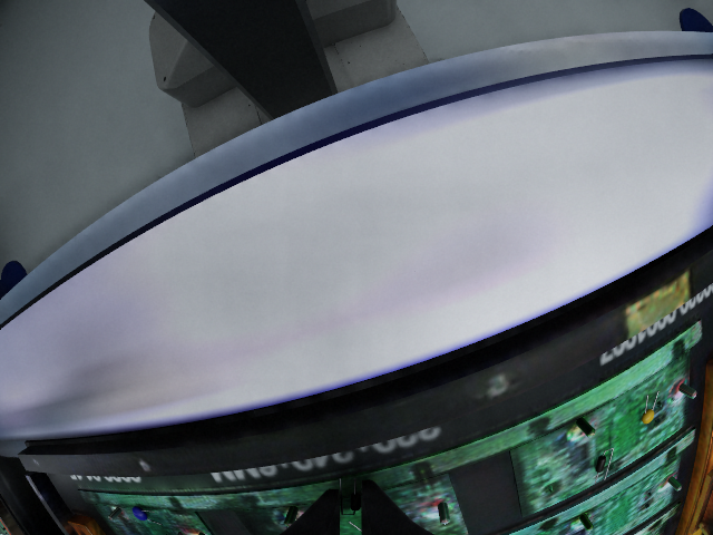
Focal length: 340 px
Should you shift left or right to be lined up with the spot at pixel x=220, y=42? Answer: left
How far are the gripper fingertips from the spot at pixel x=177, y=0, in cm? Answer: approx 33.7 cm
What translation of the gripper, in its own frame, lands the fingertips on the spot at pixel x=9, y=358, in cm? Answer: It's 14.3 cm left, 2.5 cm up and 0.9 cm forward.
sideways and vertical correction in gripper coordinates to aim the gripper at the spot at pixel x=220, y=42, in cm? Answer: To line the gripper up with the spot at pixel x=220, y=42 in its own frame, it should move 13.6 cm left and 29.0 cm up.
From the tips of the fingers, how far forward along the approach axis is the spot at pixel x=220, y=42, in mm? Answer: 196 mm or so.
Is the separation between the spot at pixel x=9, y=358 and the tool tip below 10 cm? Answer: no
